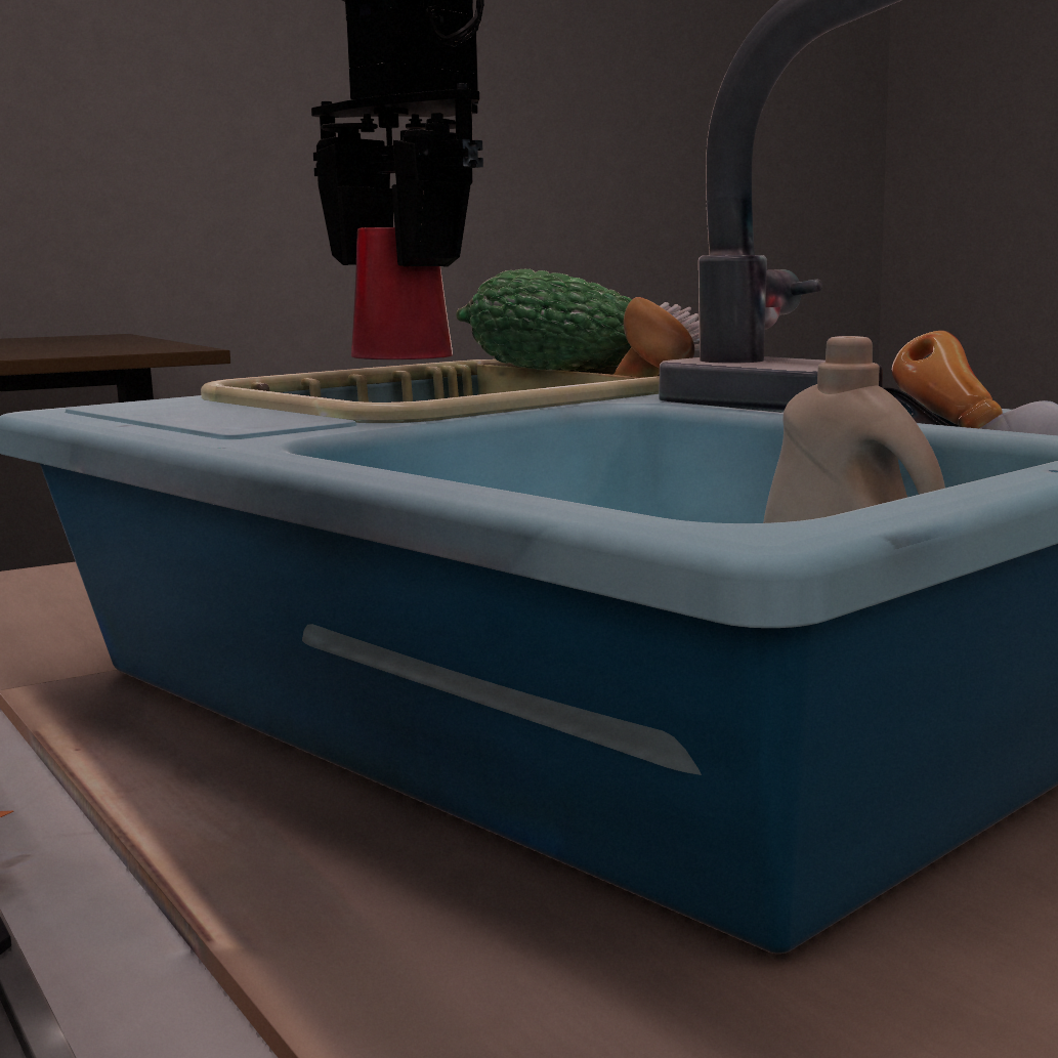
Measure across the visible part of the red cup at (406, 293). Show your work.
Real size ~ 3.7 cm
Endpoints: (354, 293), (444, 293)
Apparent size = 444 - 354 = 90 px
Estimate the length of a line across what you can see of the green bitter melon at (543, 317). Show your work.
Real size ~ 4.5 cm
Endpoints: (541, 369), (545, 271)
Apparent size = sqrt((545 - 541)**2 + (369 - 271)**2) = 98 px
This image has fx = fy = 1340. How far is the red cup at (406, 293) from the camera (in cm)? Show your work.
Depth = focal length * real size / apparent size = 1340 * 3.7 / 90 = 55.1 cm
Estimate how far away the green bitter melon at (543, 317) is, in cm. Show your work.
Depth = focal length * real size / apparent size = 1340 * 4.5 / 98 = 61.5 cm
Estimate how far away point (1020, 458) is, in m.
0.43
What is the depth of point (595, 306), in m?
0.60
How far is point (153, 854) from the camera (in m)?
0.39
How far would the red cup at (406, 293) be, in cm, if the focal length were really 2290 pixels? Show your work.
Depth = focal length * real size / apparent size = 2290 * 3.7 / 90 = 94.1 cm
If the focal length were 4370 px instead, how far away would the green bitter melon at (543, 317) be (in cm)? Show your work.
Depth = focal length * real size / apparent size = 4370 * 4.5 / 98 = 200.7 cm
